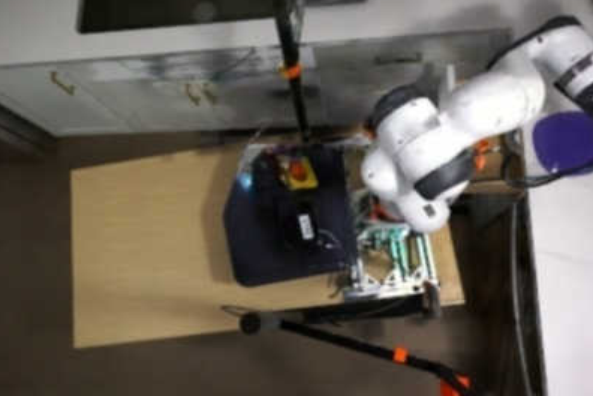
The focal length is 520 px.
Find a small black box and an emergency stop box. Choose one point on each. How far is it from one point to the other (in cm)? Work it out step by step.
Small black box: pixel (292, 213), depth ~ 142.3 cm
Emergency stop box: pixel (292, 168), depth ~ 142.0 cm
Difference in the image plane ~ 12.2 cm
Depth difference = 142.3 - 142.0 = 0.3 cm
Distance = sqrt(difference in the image plane**2 + depth difference**2) = sqrt(12.2**2 + 0.3**2) = 12.2 cm
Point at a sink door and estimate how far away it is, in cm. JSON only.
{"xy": [192, 110], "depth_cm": 225.6}
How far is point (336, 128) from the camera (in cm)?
172.4
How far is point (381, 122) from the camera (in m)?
0.951
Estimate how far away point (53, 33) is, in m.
1.833
